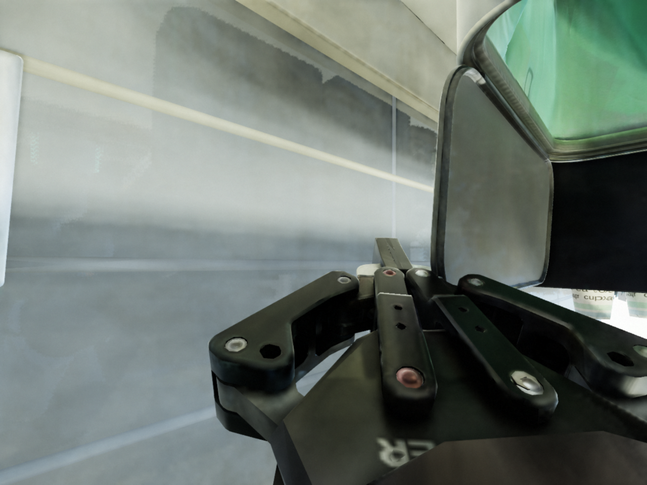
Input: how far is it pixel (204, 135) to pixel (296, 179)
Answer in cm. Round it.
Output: 9 centimeters
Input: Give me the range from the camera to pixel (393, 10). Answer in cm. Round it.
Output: 37 centimeters
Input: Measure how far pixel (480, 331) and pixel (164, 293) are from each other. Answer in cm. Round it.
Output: 19 centimeters
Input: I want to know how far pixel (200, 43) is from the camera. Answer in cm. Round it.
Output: 23 centimeters
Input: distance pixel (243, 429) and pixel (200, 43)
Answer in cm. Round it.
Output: 25 centimeters
